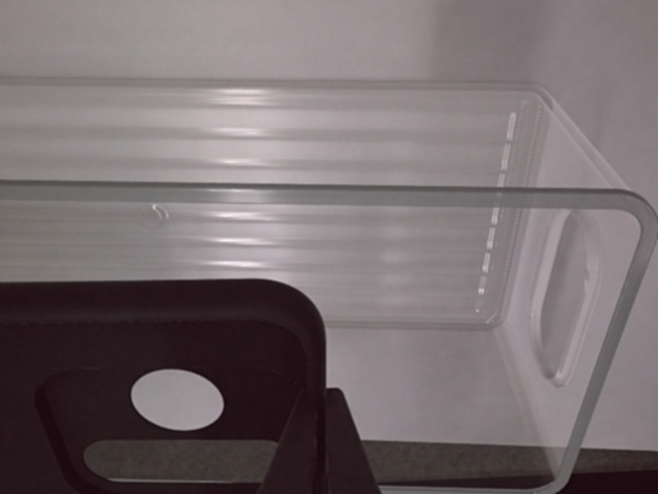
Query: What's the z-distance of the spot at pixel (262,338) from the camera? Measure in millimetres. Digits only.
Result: 121
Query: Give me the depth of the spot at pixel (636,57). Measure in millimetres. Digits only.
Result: 170
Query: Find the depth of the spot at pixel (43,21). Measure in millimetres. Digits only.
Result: 169
